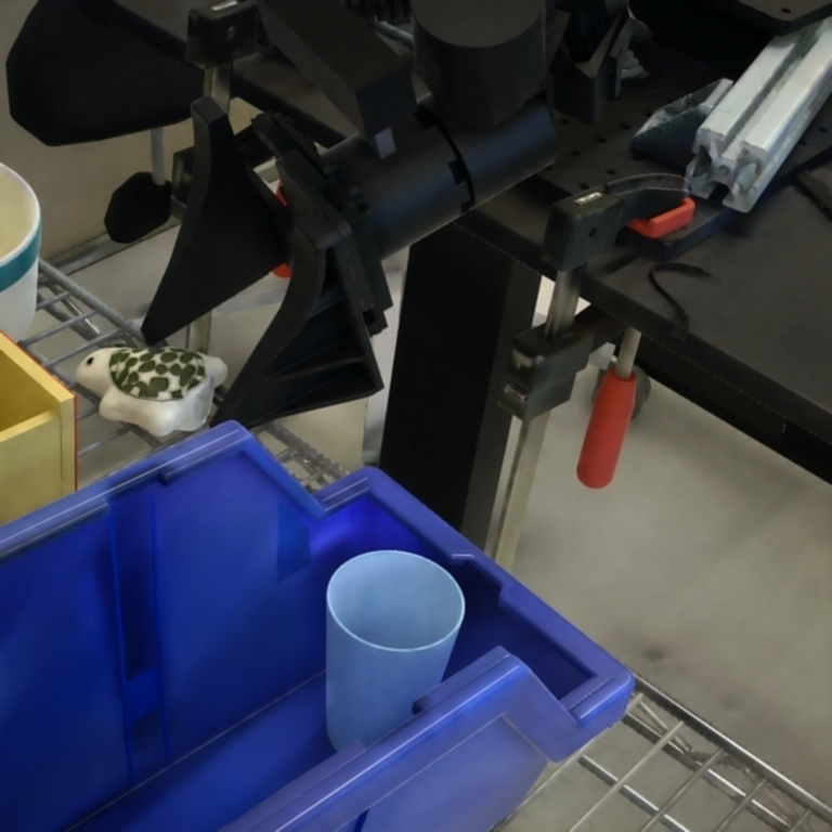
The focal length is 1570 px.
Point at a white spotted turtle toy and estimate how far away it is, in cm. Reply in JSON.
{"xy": [178, 378], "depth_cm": 72.0}
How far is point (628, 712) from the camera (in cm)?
63.3
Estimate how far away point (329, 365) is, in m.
0.703
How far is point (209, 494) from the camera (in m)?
0.528
